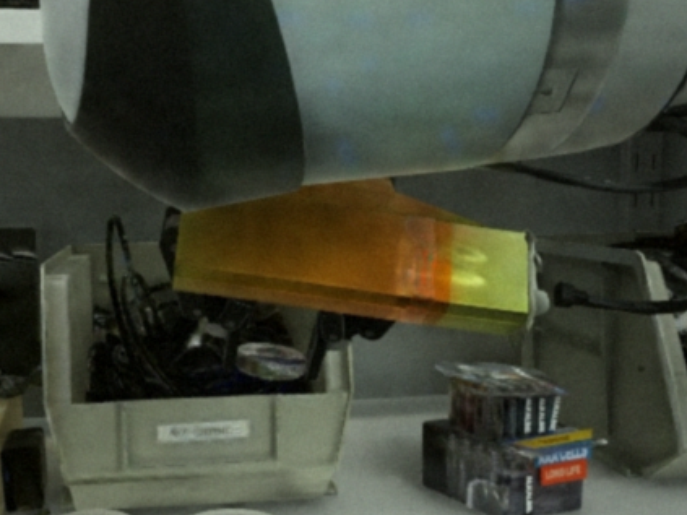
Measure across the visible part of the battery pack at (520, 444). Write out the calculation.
Real span ~ 11.6 cm
Edges: (422, 424), (587, 459)
Span in pixels = sqrt((587 - 422)**2 + (459 - 424)**2) = 169 px
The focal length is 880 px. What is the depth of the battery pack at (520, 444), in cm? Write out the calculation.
Distance from the camera = focal length * real span / span in pixels = 880 * 11.6 / 169 = 60.4 cm
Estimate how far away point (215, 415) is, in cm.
59.3
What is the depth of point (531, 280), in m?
0.335
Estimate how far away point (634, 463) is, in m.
0.692
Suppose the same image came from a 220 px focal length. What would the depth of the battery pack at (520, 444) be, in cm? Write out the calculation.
Distance from the camera = focal length * real span / span in pixels = 220 * 11.6 / 169 = 15.1 cm
